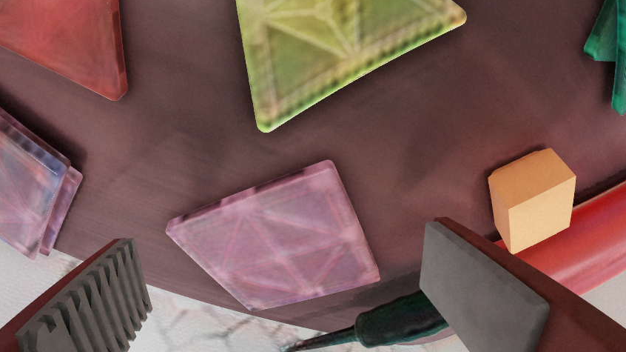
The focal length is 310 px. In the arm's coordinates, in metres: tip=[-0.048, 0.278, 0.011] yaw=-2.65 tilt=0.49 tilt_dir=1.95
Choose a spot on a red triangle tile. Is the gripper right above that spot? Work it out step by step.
Red triangle tile: at (77, 30)
Where the gripper would land: (285, 155)
Gap right in the image ≈ -0.059 m
Gap up in the image ≈ 0.055 m
Image right, in the arm's axes = (cos(yaw), sin(yaw)) = (cos(-2.65), sin(-2.65)) = (-0.882, -0.472)
Image up, in the arm's axes = (-sin(yaw), cos(yaw)) = (0.472, -0.882)
Move = gap right * image right + gap up * image up = -0.059 * (-0.882, -0.472) + 0.055 * (0.472, -0.882) = (0.078, -0.021) m
Target = tip + move = (-0.048, 0.278) + (0.078, -0.021) = (0.030, 0.257) m
Length of the move = sqrt(0.078^2 + (-0.021)^2) = 0.081 m
Lined up (within 0.02 m)? 0.081 >= 0.02, so no
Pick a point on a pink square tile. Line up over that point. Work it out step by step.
Pink square tile: at (300, 212)
Where the gripper would land: (285, 155)
Gap right in the image ≈ 0.005 m
Gap up in the image ≈ -0.021 m
Image right, in the arm's axes = (cos(yaw), sin(yaw)) = (cos(-2.65), sin(-2.65)) = (-0.882, -0.472)
Image up, in the arm's axes = (-sin(yaw), cos(yaw)) = (0.472, -0.882)
Move = gap right * image right + gap up * image up = 0.005 * (-0.882, -0.472) + (-0.021) * (0.472, -0.882) = (-0.014, 0.016) m
Target = tip + move = (-0.048, 0.278) + (-0.014, 0.016) = (-0.062, 0.294) m
Length of the move = sqrt((-0.014)^2 + 0.016^2) = 0.021 m
Lined up already (within 0.02 m)? 0.021 >= 0.02, so no
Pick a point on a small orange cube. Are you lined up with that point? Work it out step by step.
Small orange cube: at (526, 218)
Where the gripper would land: (285, 155)
Gap right in the image ≈ 0.091 m
Gap up in the image ≈ -0.010 m
Image right, in the arm's axes = (cos(yaw), sin(yaw)) = (cos(-2.65), sin(-2.65)) = (-0.882, -0.472)
Image up, in the arm's axes = (-sin(yaw), cos(yaw)) = (0.472, -0.882)
Move = gap right * image right + gap up * image up = 0.091 * (-0.882, -0.472) + (-0.010) * (0.472, -0.882) = (-0.085, -0.034) m
Target = tip + move = (-0.048, 0.278) + (-0.085, -0.034) = (-0.133, 0.244) m
Length of the move = sqrt((-0.085)^2 + (-0.034)^2) = 0.092 m
Lined up (within 0.02 m)? 0.092 >= 0.02, so no
